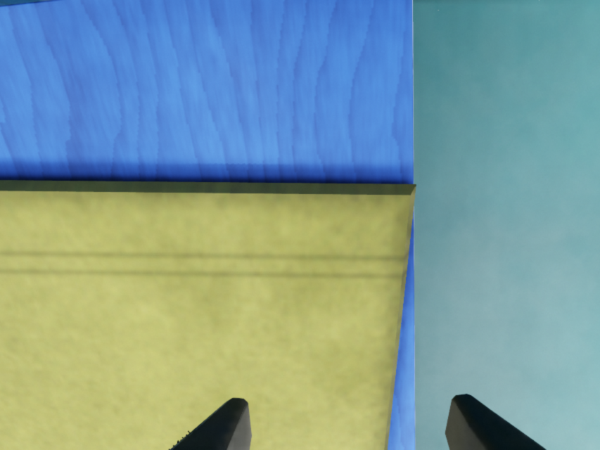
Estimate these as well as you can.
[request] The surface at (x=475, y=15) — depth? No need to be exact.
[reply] 6 inches
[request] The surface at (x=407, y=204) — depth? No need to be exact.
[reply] 4 inches
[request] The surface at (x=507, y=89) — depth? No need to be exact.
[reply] 6 inches
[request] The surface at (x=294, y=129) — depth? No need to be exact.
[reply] 4 inches
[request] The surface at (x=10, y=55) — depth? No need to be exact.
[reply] 3 inches
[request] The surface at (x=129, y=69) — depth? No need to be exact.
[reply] 3 inches
